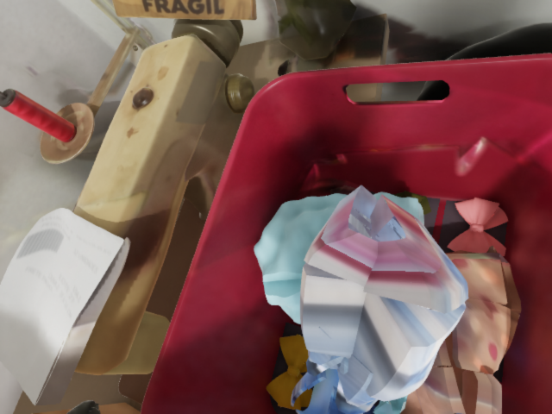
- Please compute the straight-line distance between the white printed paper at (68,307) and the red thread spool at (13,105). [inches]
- Close to 15.7 inches.
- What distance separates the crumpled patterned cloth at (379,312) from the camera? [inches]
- Roughly 8.5 inches from the viewpoint.
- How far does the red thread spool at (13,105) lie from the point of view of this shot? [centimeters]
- The red thread spool at (13,105) sits about 50.9 centimeters away.
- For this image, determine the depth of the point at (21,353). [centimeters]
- It's about 28.9 centimeters away.
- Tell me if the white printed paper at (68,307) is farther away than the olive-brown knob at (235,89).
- No
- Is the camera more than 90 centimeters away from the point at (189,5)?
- No
